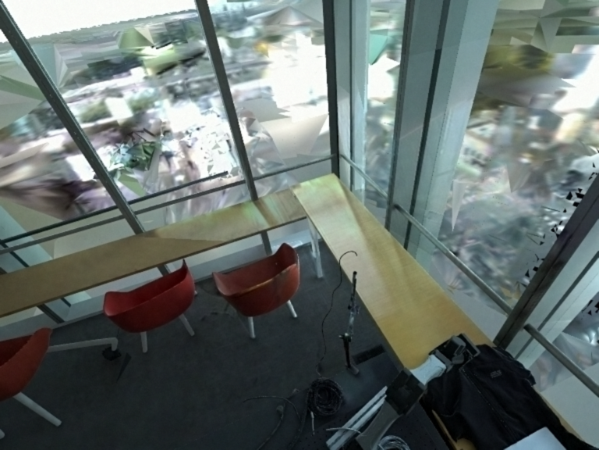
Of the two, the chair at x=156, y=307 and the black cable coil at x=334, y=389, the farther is the chair.
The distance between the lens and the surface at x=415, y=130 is 173 cm.
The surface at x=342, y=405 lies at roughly 123 cm from the camera.
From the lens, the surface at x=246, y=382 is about 215 cm away.
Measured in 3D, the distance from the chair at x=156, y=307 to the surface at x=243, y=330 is 81 cm.
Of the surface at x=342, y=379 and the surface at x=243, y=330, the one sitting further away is the surface at x=243, y=330.
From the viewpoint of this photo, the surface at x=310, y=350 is 227 cm away.
